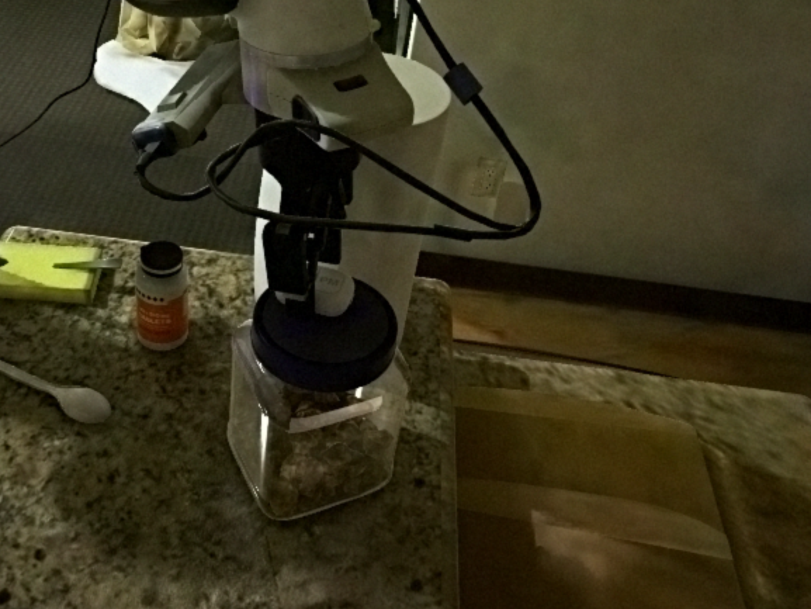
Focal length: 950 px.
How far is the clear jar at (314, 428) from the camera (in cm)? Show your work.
True span ≈ 14.4 cm
Edges: (229, 411), (396, 445)
Span in the image = sqrt((396 - 229)^2 + (445 - 411)^2) = 170 px
Depth = focal length * true span / span in the image = 950 * 14.4 / 170 = 80.5 cm
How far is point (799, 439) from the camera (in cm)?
108.5
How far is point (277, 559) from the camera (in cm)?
77.0
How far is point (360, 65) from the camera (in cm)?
60.7
